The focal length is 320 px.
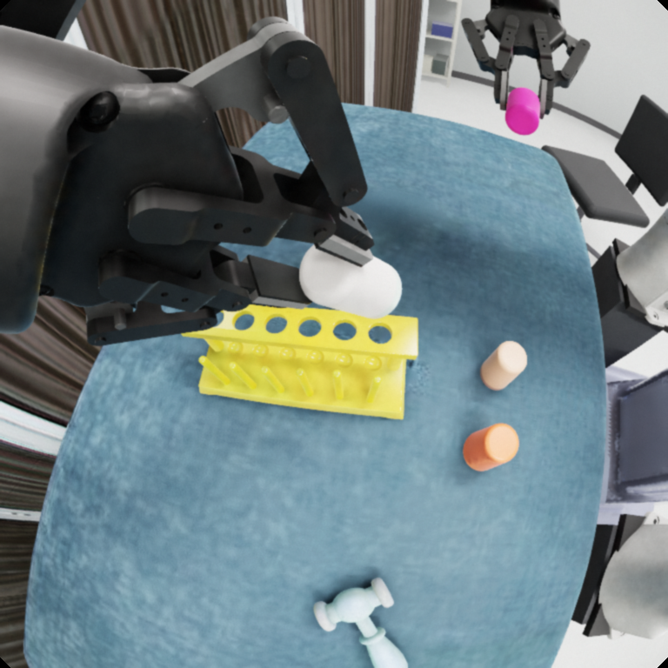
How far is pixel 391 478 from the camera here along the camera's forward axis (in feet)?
0.998

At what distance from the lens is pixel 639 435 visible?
363 millimetres

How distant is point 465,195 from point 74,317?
2.298ft

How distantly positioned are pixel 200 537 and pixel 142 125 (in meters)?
0.366

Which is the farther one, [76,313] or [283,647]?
[76,313]

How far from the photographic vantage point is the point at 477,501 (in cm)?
28.7

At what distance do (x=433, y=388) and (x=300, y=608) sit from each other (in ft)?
0.932

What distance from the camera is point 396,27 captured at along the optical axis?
0.888 metres

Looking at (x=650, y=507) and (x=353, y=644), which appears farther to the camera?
(x=650, y=507)

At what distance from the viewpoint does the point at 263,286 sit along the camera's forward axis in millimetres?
137

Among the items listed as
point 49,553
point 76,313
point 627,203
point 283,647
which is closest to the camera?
point 283,647

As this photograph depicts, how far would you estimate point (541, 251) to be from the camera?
0.432 meters

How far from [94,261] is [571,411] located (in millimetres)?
458

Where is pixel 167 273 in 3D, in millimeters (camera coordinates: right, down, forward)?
(-53, -19, 91)

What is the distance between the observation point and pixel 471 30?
0.629 ft

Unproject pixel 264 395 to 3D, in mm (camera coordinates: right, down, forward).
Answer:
(-74, 66, 335)

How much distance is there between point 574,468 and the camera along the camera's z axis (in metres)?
0.287

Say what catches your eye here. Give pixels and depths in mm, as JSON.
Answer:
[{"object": "peach cylinder", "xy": [509, 351], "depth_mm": 302}, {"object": "pink cup", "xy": [524, 124], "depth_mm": 190}, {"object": "yellow test tube rack", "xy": [343, 374], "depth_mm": 342}, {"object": "toy hammer", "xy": [356, 605], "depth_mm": 219}]
